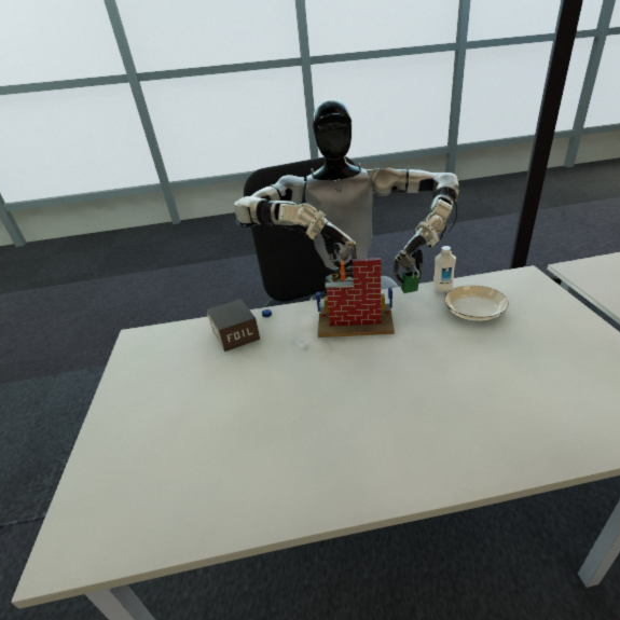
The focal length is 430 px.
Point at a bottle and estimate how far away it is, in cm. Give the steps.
Location: (441, 280)
Opposite edges: (443, 292), (446, 246)
Apparent size = √((446 − 443)² + (292 − 246)²) = 46 px
Physical size ≈ 14.7 cm
Depth = focal length × physical size / apparent size = 430 × 14.7 / 46 = 137.4 cm
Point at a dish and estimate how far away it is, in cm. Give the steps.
Location: (478, 305)
Opposite edges: (445, 302), (508, 302)
Apparent size = 508 − 445 = 63 px
Physical size ≈ 18.1 cm
Depth = focal length × physical size / apparent size = 430 × 18.1 / 63 = 123.5 cm
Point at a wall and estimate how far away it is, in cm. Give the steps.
Location: (350, 314)
Opposite edges: (315, 299), (392, 295)
Apparent size = √((392 − 315)² + (299 − 295)²) = 77 px
Physical size ≈ 22.4 cm
Depth = focal length × physical size / apparent size = 430 × 22.4 / 77 = 125.1 cm
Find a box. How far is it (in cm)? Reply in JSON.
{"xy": [237, 331], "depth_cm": 119.7}
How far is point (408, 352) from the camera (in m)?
1.156
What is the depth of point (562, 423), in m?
0.923
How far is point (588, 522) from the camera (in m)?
1.514
